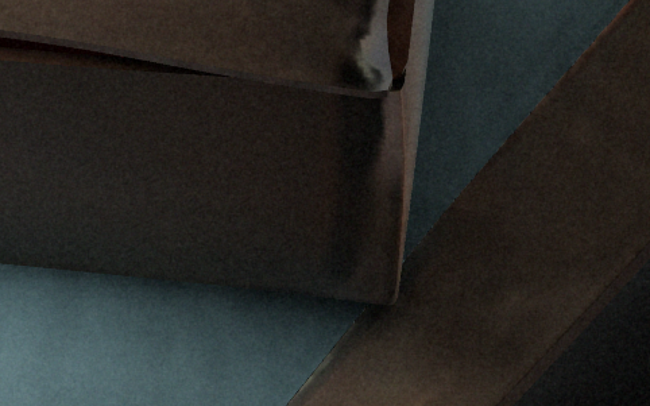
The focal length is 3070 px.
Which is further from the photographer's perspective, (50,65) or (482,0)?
(482,0)

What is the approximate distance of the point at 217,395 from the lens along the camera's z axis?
2.576 feet

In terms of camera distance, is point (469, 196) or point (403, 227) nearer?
point (403, 227)

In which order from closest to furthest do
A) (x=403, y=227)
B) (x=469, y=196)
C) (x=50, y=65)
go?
1. (x=50, y=65)
2. (x=403, y=227)
3. (x=469, y=196)

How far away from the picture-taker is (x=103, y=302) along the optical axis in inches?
31.29

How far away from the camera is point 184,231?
76.2cm

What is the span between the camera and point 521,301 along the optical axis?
0.798 meters

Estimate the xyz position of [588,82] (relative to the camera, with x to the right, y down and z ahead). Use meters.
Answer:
(0.071, -0.032, 0.824)

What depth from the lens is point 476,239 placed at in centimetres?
80.5

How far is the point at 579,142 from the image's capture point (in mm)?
817

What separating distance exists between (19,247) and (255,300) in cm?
6.3

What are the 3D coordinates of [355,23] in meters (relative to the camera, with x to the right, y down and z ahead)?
(0.007, -0.039, 0.667)

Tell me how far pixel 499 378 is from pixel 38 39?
7.26 inches

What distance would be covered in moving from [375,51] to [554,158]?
0.525 ft

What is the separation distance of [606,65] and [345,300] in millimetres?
99

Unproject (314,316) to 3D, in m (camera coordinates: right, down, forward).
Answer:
(-0.003, 0.029, 0.794)

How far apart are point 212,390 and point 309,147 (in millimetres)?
106

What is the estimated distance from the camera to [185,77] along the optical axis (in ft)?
2.191

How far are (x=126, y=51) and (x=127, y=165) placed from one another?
65 millimetres

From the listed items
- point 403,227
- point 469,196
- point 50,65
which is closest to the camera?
point 50,65

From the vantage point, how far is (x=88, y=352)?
31.07 inches

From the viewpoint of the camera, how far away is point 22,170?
2.396 ft

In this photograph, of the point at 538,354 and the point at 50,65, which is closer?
the point at 50,65
